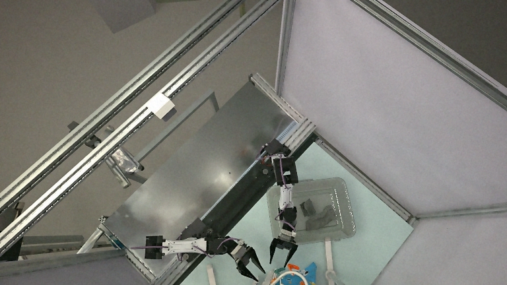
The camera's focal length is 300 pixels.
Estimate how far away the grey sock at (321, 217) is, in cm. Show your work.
True span ≈ 17.6 cm
Opposite edges: (305, 227), (333, 210)
Span in the image = √((333 − 305)² + (227 − 210)²) = 33 px
Depth = focal length × true span ÷ span in the image = 300 × 17.6 ÷ 33 = 160.0 cm
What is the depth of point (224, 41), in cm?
83.7
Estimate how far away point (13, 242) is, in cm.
71.7
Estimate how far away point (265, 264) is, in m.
1.577
